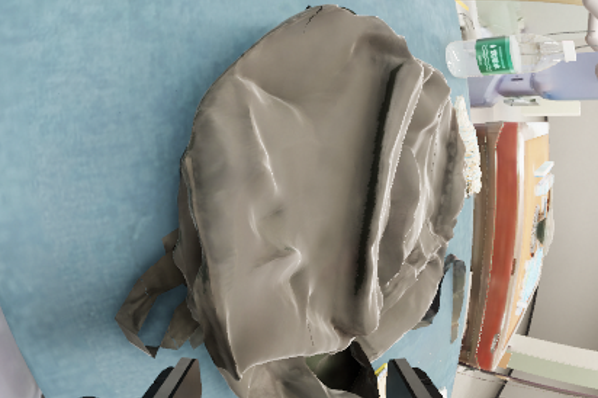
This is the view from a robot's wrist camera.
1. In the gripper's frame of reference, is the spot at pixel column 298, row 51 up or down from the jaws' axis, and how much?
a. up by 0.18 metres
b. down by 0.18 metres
a
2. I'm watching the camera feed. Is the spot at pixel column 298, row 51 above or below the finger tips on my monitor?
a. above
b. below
a
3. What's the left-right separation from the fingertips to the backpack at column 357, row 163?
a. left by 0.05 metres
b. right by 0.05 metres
b
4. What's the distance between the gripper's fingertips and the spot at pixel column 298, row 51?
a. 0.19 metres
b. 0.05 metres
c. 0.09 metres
a
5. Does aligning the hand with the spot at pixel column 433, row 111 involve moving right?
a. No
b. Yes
b
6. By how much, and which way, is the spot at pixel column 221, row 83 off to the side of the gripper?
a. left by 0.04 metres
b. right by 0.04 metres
a
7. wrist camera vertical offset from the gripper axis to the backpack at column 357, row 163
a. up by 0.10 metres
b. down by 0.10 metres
a
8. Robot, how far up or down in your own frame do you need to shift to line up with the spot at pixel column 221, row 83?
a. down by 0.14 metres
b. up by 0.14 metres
b
